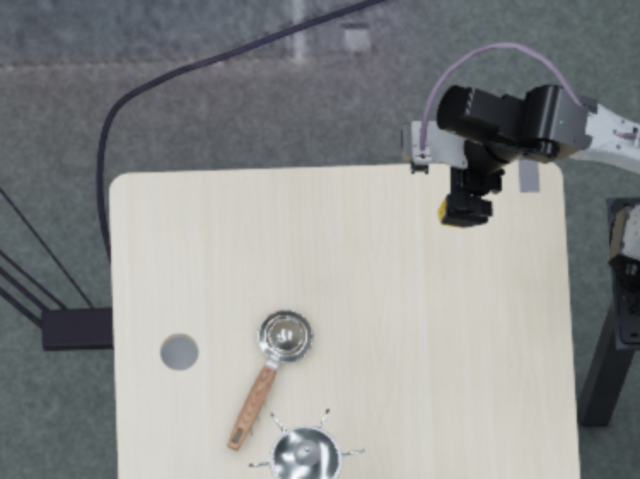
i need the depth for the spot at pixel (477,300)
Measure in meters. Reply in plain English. Depth: 4.76 m.
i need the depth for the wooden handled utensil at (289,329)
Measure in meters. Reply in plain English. Depth: 4.72 m.
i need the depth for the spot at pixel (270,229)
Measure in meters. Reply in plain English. Depth: 4.79 m.
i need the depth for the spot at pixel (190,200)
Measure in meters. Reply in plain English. Depth: 4.80 m.
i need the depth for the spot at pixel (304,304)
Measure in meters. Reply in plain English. Depth: 4.76 m.
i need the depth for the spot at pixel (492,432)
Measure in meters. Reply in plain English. Depth: 4.71 m.
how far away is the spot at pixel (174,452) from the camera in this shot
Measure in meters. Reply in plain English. Roughly 4.69 m.
